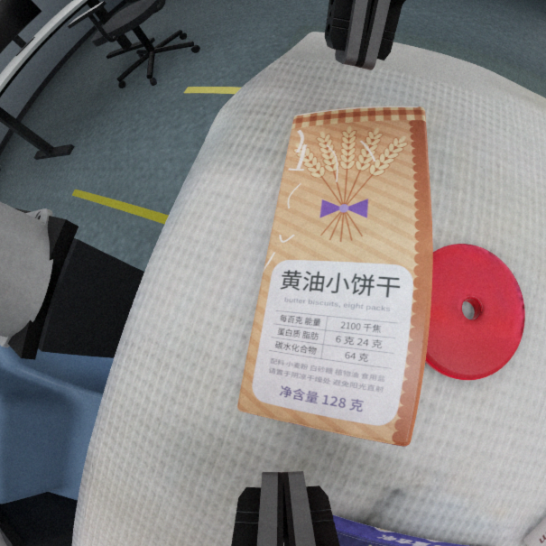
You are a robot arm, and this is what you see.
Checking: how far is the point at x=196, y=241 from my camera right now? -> ~244 mm
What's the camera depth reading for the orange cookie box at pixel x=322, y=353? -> ~138 mm
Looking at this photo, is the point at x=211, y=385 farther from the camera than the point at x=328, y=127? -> yes
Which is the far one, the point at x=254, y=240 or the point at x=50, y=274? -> the point at x=50, y=274
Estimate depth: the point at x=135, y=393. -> ~218 mm
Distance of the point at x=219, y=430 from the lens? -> ~195 mm
